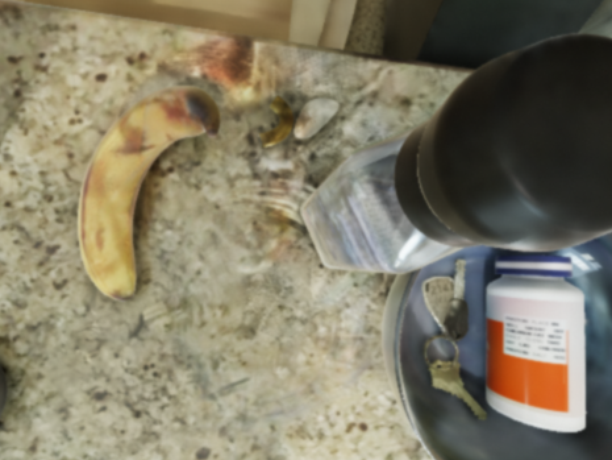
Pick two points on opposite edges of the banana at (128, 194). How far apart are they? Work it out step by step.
Physical size ≈ 13.8 cm
Edge pixels: (88, 273), (185, 85)
Apparent size = √((185 - 88)² + (273 - 85)²) = 212 px
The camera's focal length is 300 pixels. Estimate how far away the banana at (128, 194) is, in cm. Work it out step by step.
Distance from the camera = focal length · physical size / apparent size = 300 · 13.8 / 212 = 19.5 cm
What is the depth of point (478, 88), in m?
0.071
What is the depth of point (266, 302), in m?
0.233
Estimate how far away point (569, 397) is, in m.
0.179
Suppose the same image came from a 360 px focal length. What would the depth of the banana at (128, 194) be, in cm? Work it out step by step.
Distance from the camera = focal length · physical size / apparent size = 360 · 13.8 / 212 = 23.4 cm
